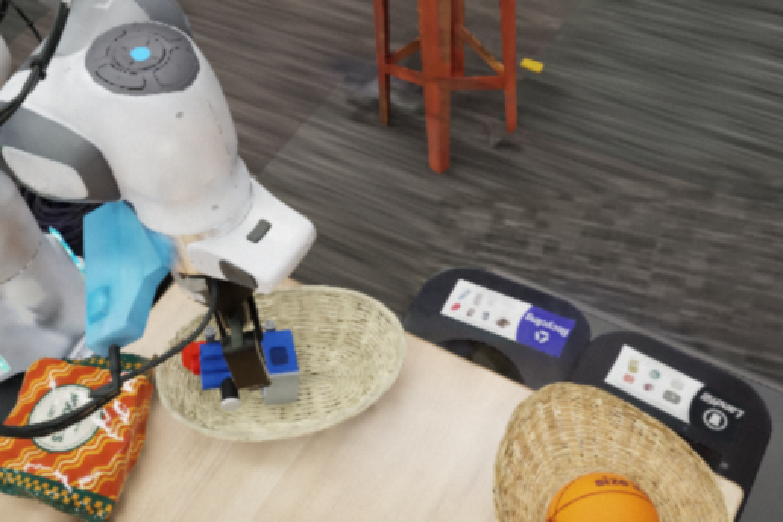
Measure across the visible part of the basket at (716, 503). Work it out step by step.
Physical span ≈ 16.1 cm
Opposite edges: (496, 452), (696, 452)
Span in pixels = 696 - 496 = 200 px
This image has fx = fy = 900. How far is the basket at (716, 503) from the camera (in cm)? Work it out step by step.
Distance from the camera = focal length * physical span / span in pixels = 900 * 16.1 / 200 = 72.5 cm
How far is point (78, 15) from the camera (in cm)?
65.5
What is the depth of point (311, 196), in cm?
240.7
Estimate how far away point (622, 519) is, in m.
0.676
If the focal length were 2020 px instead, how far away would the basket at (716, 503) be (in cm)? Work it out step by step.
Distance from the camera = focal length * physical span / span in pixels = 2020 * 16.1 / 200 = 162.6 cm
